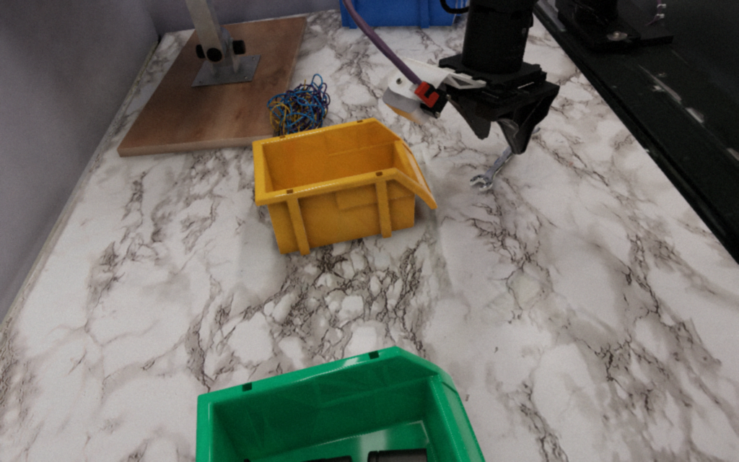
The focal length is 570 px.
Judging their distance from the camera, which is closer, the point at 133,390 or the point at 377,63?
the point at 133,390

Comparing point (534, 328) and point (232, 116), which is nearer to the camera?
point (534, 328)

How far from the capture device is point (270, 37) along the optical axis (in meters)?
1.049

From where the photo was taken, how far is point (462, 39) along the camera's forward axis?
98.2cm

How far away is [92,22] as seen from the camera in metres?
0.902

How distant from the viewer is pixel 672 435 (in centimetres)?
41.4

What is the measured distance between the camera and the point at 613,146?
27.28 inches

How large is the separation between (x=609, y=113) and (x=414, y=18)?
434 millimetres

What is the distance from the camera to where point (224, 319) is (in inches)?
21.66

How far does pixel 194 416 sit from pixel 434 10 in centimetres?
81.2

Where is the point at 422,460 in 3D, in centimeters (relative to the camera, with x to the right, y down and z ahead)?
(3.6, 15.6, 39.0)

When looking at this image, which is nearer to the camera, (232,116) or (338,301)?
(338,301)

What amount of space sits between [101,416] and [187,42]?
79.3 cm

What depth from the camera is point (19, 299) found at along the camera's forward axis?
604 mm

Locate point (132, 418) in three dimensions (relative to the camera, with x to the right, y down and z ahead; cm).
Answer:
(-19.7, 15.6, 47.7)

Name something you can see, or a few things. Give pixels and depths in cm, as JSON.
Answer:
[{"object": "orange bin", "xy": [364, 186], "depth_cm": 57.0}, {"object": "silver open-end wrench", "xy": [502, 159], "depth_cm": 69.0}]

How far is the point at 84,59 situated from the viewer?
860 mm

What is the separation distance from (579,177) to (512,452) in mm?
352
